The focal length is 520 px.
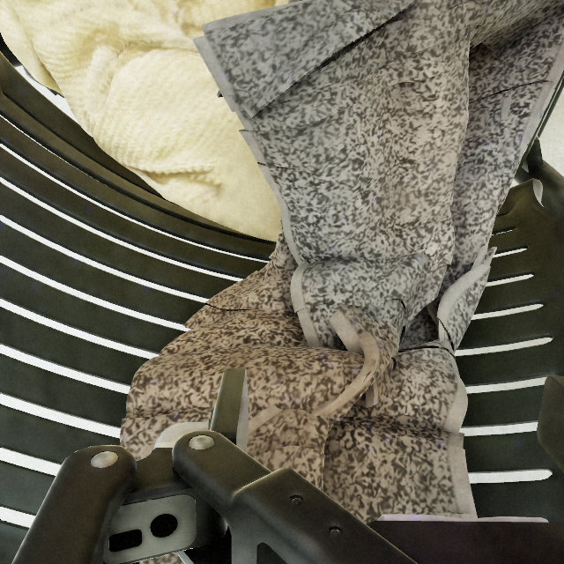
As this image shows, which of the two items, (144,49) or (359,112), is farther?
(144,49)

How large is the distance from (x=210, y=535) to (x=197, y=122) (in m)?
0.295

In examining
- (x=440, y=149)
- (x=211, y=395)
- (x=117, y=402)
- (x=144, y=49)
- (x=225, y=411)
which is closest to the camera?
(x=225, y=411)

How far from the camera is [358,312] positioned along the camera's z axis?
0.280 meters

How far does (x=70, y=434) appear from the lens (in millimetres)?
292

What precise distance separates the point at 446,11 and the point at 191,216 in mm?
241

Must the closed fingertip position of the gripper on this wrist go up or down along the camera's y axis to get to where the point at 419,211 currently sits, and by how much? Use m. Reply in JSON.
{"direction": "up", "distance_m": 0.071}

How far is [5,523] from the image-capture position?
10.44 inches

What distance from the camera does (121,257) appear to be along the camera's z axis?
0.360 metres

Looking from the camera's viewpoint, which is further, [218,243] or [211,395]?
[218,243]

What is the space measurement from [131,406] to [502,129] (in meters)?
0.263

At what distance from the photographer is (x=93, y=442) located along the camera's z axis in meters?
0.294

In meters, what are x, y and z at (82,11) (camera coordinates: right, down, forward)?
(-0.135, -0.182, 0.353)

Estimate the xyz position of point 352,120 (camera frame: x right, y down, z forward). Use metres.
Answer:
(0.037, -0.084, 0.272)

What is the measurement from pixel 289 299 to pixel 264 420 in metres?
0.088

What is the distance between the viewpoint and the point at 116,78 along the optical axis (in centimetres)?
34.1

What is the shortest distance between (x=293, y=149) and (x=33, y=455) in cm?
21.5

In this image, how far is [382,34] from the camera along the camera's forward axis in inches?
10.51

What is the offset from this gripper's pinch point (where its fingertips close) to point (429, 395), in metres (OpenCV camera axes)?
(0.043, 0.027, 0.103)

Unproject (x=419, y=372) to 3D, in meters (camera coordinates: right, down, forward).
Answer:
(0.073, 0.048, 0.276)

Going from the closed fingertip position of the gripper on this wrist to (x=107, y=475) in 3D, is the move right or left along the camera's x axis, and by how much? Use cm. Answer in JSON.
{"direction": "left", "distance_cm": 6.6}

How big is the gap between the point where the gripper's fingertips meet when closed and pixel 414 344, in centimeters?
15.3

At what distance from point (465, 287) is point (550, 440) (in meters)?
0.170

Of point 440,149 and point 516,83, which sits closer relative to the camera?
point 440,149

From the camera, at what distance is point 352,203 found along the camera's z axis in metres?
0.279

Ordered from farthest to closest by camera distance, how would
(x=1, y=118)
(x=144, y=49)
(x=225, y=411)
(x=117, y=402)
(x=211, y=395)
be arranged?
(x=1, y=118)
(x=144, y=49)
(x=117, y=402)
(x=211, y=395)
(x=225, y=411)

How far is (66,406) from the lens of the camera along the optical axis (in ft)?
0.980
